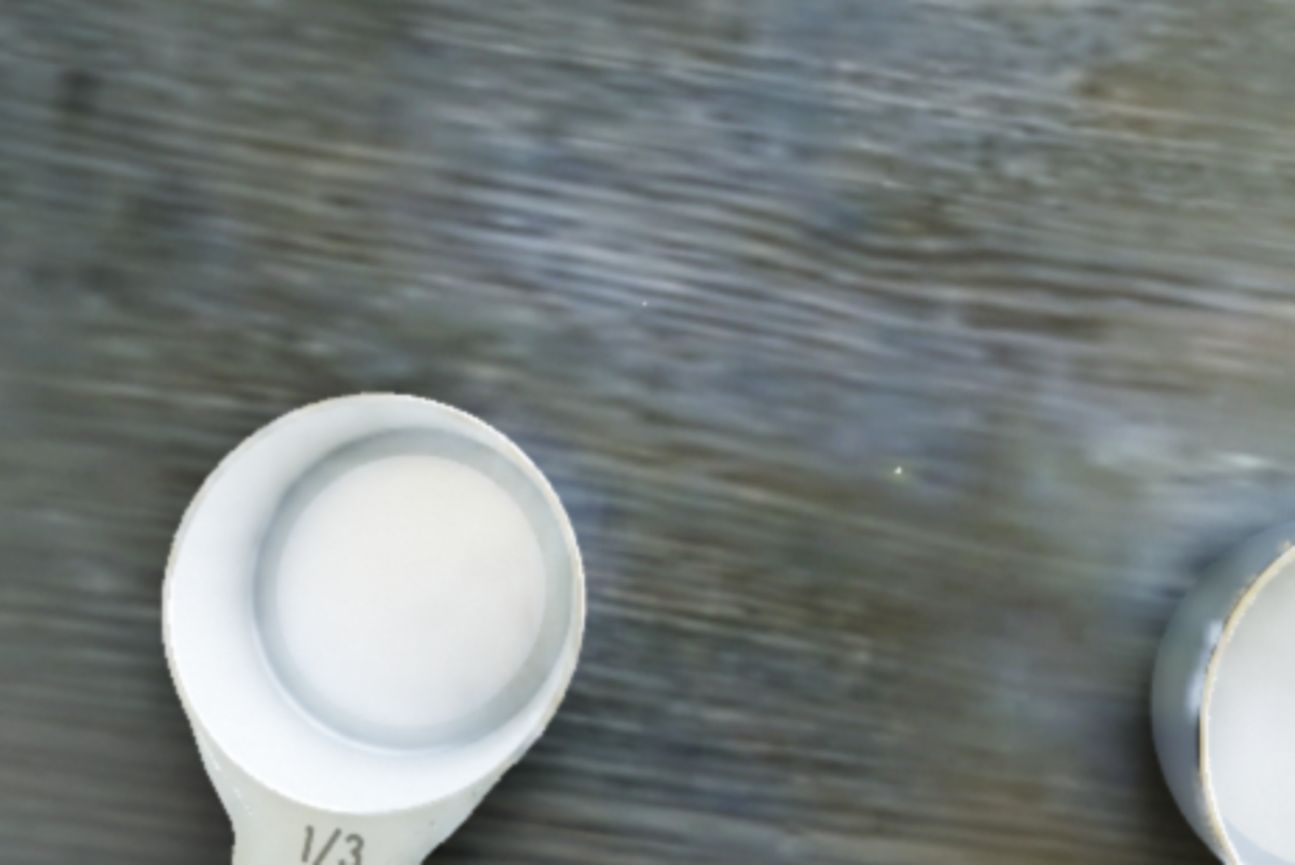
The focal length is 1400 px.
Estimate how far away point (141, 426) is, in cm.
24.6
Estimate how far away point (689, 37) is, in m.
0.25
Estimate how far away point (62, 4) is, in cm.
25.2
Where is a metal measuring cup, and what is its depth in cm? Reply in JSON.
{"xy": [412, 634], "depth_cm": 24.1}
